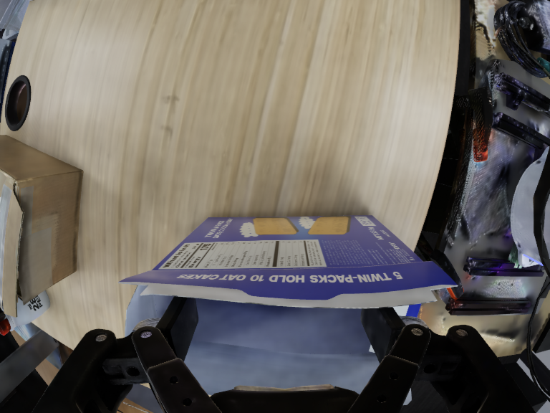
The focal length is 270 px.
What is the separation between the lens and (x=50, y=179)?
0.226m

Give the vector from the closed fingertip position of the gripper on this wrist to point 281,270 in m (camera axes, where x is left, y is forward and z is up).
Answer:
(-0.001, 0.001, 0.013)

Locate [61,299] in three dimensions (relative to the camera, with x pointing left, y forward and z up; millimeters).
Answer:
(368, 337, -160)

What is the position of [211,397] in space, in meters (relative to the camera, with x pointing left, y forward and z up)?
(0.018, 0.061, -0.054)

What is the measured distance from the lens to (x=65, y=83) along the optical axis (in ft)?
0.848

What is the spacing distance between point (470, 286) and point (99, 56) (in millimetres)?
630

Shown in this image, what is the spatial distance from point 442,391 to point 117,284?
376mm

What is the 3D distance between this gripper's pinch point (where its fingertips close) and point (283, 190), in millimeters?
145

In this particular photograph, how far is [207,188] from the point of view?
0.276 metres

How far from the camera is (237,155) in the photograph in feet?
0.873

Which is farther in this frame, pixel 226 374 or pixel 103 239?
pixel 103 239

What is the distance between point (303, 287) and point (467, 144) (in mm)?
340

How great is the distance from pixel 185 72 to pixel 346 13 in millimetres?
185

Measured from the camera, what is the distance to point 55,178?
0.768 ft

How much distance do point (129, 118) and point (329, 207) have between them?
0.246 m

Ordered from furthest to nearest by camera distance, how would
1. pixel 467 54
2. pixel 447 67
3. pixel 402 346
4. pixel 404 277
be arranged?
pixel 467 54 → pixel 447 67 → pixel 404 277 → pixel 402 346

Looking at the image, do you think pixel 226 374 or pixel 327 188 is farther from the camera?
pixel 327 188

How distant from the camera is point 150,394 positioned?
53.7cm

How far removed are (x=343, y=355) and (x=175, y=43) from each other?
33.4cm

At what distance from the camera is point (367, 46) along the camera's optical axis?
0.231m

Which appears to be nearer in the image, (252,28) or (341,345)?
(341,345)

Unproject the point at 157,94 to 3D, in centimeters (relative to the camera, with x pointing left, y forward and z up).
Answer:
(13.0, 25.7, 12.4)

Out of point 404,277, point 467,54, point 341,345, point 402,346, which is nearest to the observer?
point 402,346

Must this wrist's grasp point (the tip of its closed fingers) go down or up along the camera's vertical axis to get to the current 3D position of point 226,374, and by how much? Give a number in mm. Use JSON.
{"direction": "down", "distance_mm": 53}

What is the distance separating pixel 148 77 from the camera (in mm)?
253

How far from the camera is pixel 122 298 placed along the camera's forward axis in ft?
1.048

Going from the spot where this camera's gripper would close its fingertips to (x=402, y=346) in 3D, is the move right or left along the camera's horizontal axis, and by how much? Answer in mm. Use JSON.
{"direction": "right", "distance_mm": 40}
